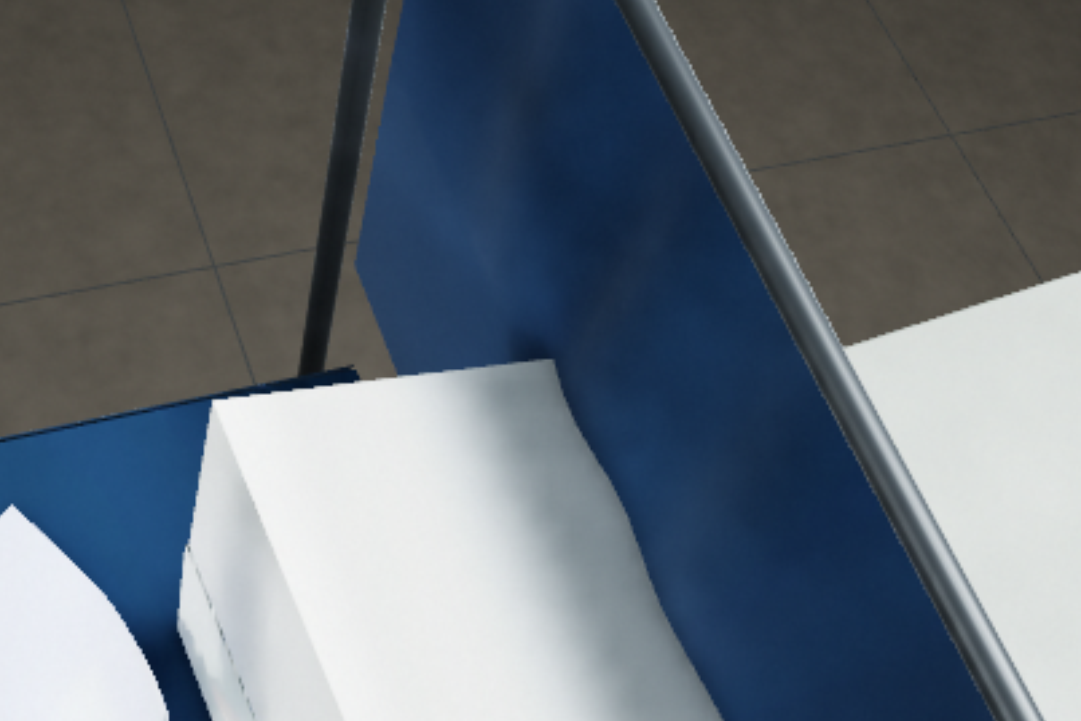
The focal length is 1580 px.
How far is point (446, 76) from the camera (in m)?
0.99
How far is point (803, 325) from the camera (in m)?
0.64
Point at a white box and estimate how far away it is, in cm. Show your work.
Pixel: (478, 599)
Endpoints: (244, 687), (635, 537)
Span in pixels = √((635 - 244)² + (687 - 537)²) = 419 px
Actual span ≈ 23.8 cm
Distance from the camera = focal length · actual span / span in pixels = 1580 · 23.8 / 419 = 89.7 cm
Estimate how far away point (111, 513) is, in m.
1.10
